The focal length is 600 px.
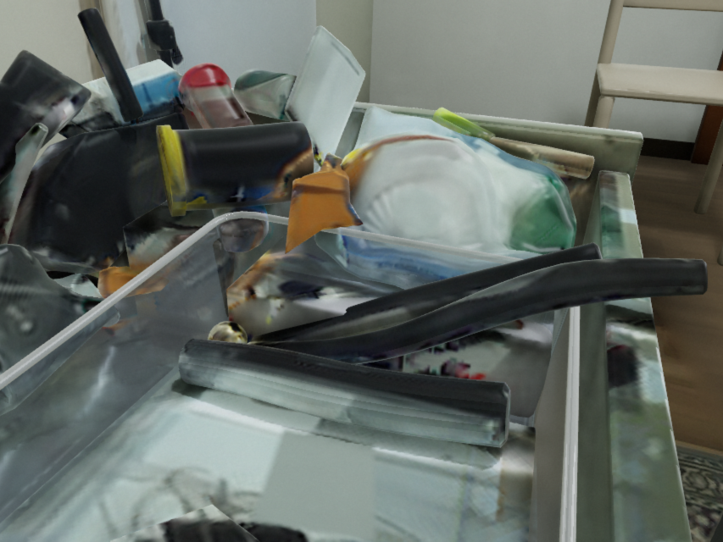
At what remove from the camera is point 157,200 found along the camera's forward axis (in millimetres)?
326

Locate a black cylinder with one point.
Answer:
(210,168)

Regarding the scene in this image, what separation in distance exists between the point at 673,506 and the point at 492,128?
0.245 meters

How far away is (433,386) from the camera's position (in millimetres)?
207

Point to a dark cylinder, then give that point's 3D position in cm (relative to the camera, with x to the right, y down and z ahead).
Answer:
(368,403), at (0.2, 4.6, 20.7)

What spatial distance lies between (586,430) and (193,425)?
137 mm

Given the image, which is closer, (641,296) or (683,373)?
(641,296)

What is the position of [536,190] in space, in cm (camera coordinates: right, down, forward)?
(8.4, -3.9, 29.0)

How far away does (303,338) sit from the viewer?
0.257 metres

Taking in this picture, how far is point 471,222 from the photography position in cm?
27.2

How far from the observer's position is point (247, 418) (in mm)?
223

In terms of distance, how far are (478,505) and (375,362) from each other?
0.274 ft

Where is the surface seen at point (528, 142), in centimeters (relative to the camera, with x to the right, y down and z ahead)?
(9.3, -7.2, 33.4)

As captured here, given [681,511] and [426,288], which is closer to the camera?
[681,511]

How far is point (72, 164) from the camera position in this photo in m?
0.281

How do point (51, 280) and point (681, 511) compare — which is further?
point (51, 280)

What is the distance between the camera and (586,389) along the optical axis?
0.694 feet

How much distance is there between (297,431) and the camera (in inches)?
8.52

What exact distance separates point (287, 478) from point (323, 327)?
0.244ft
